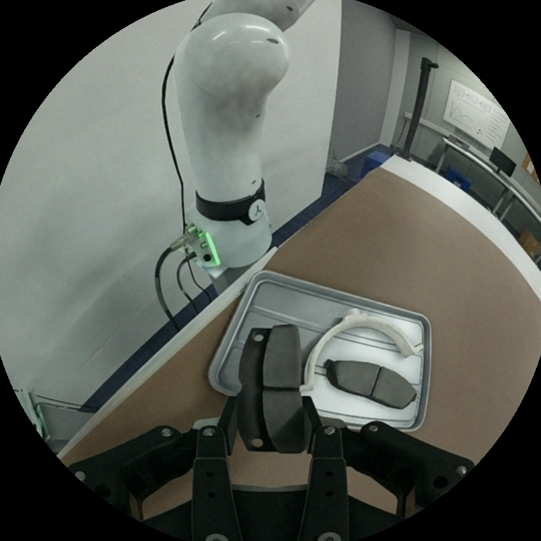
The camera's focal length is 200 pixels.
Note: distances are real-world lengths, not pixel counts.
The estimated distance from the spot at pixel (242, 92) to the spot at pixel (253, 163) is 5.0in.
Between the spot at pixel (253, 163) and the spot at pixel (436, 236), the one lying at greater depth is the spot at pixel (436, 236).
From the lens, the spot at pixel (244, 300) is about 8.2in away.
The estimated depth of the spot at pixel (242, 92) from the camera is 4.5in.
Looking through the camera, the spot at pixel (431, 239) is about 11.4in away.
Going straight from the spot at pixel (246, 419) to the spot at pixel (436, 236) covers 17.3in.
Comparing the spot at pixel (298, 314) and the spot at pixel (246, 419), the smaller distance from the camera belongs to the spot at pixel (246, 419).
